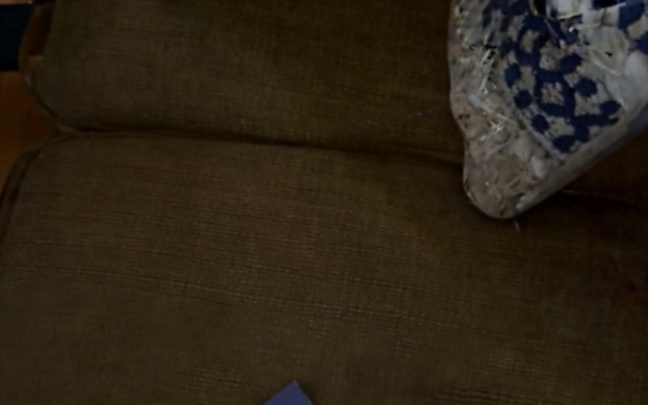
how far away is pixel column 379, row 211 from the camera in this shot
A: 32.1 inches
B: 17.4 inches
A
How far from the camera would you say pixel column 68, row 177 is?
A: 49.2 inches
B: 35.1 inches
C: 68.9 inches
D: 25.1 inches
B
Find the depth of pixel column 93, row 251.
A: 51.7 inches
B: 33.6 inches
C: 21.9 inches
B
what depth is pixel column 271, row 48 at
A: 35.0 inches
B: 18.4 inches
A
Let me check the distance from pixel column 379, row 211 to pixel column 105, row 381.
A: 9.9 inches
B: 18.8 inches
A
